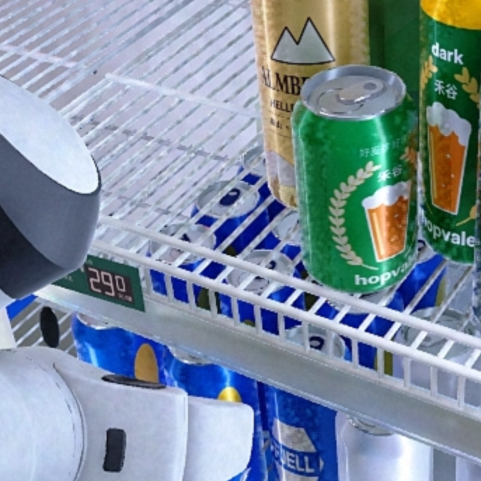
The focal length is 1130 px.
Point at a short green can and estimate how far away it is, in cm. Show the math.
Pixel: (363, 159)
Opposite edges: (354, 64), (354, 294)
Size in the image = 294 − 64 = 230 px
True size ≈ 12.4 cm
Distance = focal length × true size / size in the image = 1130 × 12.4 / 230 = 60.9 cm
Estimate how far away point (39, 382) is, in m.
0.544
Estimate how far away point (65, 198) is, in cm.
48.1
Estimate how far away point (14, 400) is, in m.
0.507
